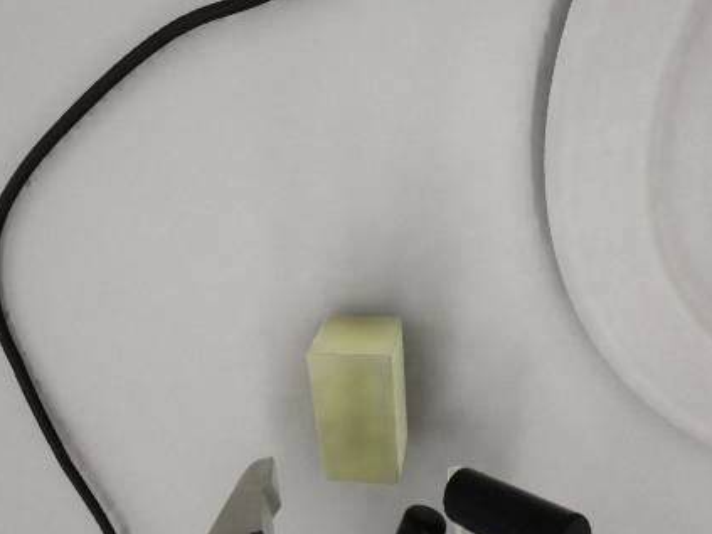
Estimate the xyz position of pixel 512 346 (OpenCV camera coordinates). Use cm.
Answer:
(4.2, 2.1, 12.1)

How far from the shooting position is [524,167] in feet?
0.34

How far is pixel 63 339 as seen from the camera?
5.99 inches

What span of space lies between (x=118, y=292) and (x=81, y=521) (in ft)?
0.33

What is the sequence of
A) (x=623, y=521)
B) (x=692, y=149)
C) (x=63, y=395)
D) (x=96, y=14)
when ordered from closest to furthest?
(x=692, y=149)
(x=96, y=14)
(x=623, y=521)
(x=63, y=395)

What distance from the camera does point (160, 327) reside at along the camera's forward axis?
143 mm

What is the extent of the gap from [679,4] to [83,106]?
128 mm

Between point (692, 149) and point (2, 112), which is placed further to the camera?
point (2, 112)

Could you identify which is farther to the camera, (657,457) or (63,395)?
(63,395)

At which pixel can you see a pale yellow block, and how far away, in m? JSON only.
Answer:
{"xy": [372, 393], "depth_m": 0.113}

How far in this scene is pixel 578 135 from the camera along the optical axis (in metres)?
0.09

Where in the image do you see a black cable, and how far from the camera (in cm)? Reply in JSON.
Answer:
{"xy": [53, 135], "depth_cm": 12.3}

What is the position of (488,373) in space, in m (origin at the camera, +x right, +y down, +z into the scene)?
(0.037, 0.029, 0.125)

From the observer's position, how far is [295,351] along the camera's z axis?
136mm

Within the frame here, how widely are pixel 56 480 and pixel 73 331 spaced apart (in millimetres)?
64

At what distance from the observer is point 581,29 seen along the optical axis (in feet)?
0.26

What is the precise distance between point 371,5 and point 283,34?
20mm

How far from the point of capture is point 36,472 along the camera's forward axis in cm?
17.8

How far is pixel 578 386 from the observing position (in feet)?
0.40
